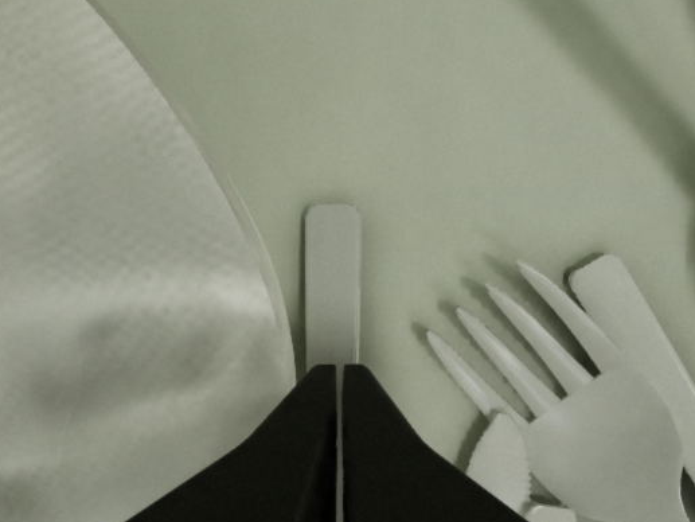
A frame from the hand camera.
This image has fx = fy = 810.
Is distance camera to the spot at (x=233, y=506) smaller than 3.6 cm? Yes or no? -> No.
Give me the range from the camera to the spot at (x=561, y=232). Give it in cm. Round it. Digits only. -> 14
Determine the distance from the spot at (x=641, y=257) to the spot at (x=671, y=94). Give it in cm. Round it. Digits only. -> 3
what is distance of the spot at (x=653, y=176) to the camera
Give it in cm. Round it. Digits only. -> 14
Give me the depth of the spot at (x=641, y=257). Give it in cm. Round it. Digits only. -> 14
